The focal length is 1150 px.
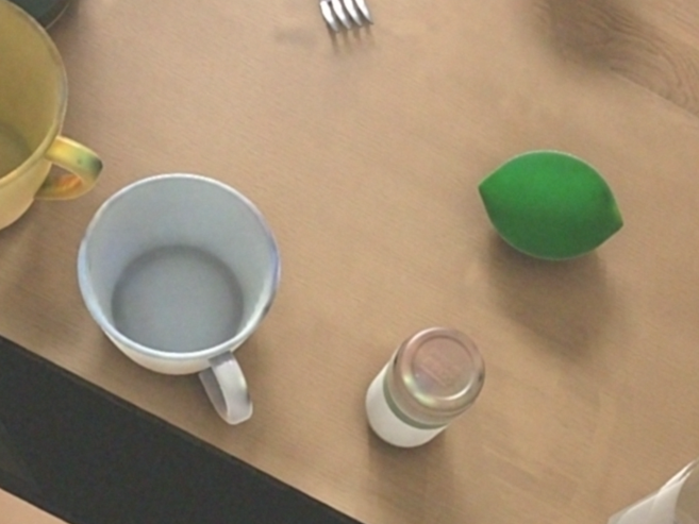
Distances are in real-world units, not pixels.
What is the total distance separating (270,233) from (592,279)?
9.21 inches

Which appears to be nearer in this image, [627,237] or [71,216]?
[71,216]

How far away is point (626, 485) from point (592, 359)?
81 millimetres

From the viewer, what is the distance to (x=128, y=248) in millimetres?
676

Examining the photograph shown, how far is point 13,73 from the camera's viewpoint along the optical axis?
2.189 ft

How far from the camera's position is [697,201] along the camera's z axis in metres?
0.780

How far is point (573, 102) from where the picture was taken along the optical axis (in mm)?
791

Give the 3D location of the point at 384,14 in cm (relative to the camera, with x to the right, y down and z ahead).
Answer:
(2.4, -17.1, 79.0)

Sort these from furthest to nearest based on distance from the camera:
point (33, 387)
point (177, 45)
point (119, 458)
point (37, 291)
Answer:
point (119, 458)
point (33, 387)
point (177, 45)
point (37, 291)

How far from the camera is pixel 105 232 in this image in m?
0.637

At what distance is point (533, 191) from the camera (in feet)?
2.264

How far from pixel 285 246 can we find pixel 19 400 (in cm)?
32.1

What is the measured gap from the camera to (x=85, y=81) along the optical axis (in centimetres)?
73.7

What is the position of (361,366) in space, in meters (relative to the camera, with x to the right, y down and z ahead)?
(0.007, 0.064, 0.702)

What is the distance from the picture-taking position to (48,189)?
0.650 meters

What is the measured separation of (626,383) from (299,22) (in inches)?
12.71

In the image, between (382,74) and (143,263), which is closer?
(143,263)
